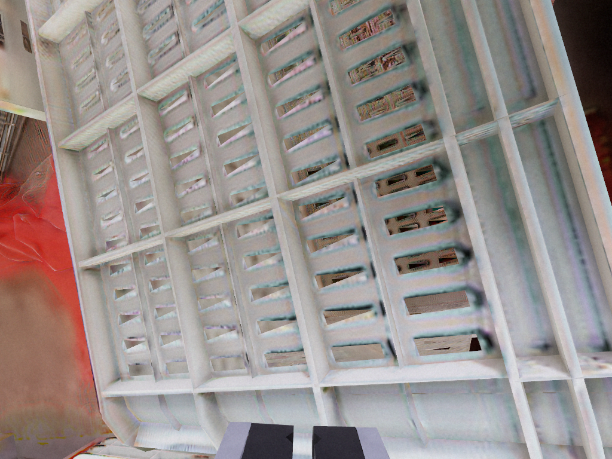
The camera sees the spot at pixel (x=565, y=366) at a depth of 11.2 centimeters.
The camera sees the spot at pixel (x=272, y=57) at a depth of 16.7 centimeters.
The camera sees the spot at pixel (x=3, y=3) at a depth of 25.1 centimeters.
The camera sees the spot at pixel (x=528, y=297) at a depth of 12.4 centimeters.
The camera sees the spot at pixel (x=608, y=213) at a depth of 10.0 centimeters.
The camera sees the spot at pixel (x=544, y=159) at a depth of 11.9 centimeters.
